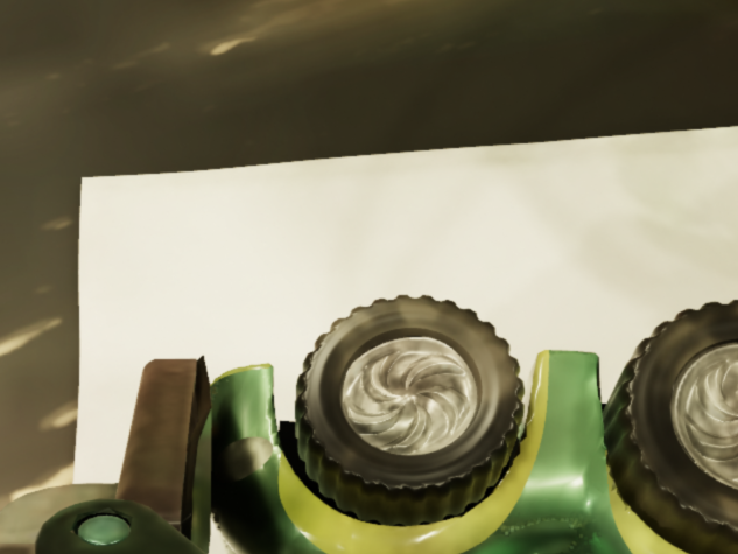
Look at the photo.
**i need the depth for the spot at pixel (306, 497)
Answer in metres.**
Approximately 0.156 m

**Is the spot at pixel (60, 521) set back farther from the camera than the spot at pixel (110, 288)? (Y/N)**
N

**the spot at pixel (54, 74) vs the spot at pixel (216, 339), which is further away**
The spot at pixel (54, 74)

